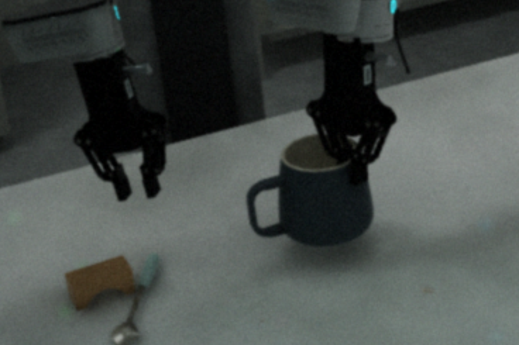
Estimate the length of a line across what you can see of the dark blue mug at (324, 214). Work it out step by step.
Real span ≈ 9.5 cm
Edge pixels: (278, 175), (353, 239)
Span in the image = sqrt((353 - 278)^2 + (239 - 175)^2) = 99 px
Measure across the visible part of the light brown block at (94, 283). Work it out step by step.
Real span ≈ 6.3 cm
Edge pixels: (69, 292), (132, 272)
Span in the image = sqrt((132 - 69)^2 + (292 - 272)^2) = 66 px
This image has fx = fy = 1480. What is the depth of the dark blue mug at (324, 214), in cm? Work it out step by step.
Depth = focal length * real span / span in the image = 1480 * 9.5 / 99 = 142.0 cm
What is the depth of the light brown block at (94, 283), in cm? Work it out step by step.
Depth = focal length * real span / span in the image = 1480 * 6.3 / 66 = 141.3 cm
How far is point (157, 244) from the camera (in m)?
1.49
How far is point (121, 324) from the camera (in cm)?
136.0
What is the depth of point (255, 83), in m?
1.90
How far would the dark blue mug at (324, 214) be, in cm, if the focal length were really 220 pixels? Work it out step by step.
Depth = focal length * real span / span in the image = 220 * 9.5 / 99 = 21.1 cm
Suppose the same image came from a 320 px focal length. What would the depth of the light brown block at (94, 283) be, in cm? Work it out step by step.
Depth = focal length * real span / span in the image = 320 * 6.3 / 66 = 30.5 cm
